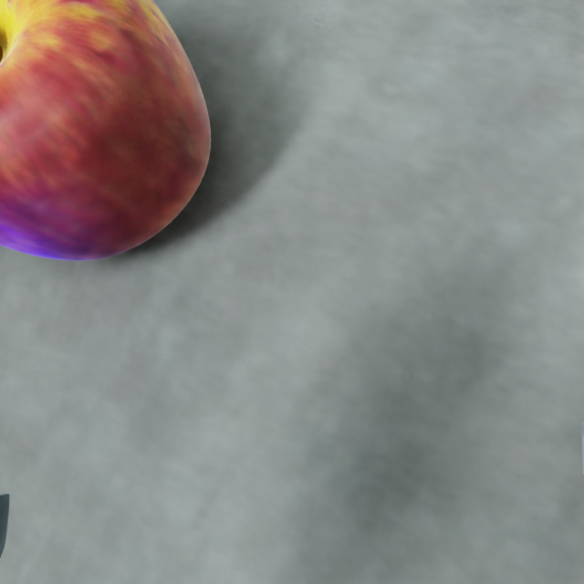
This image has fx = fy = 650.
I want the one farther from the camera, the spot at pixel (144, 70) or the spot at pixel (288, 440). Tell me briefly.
The spot at pixel (288, 440), it's more distant.

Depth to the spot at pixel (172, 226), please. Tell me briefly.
Close to 183 mm.

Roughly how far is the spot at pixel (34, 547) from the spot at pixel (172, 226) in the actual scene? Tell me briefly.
I get 90 mm.

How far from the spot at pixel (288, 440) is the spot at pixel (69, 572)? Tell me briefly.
~63 mm

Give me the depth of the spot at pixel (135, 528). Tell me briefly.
Maybe 161 mm.

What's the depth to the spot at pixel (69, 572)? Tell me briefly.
Maybe 161 mm.

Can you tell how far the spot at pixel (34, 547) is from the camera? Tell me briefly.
Roughly 164 mm from the viewpoint.

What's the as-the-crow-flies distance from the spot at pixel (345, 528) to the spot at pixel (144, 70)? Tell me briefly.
Straight line: 111 mm.

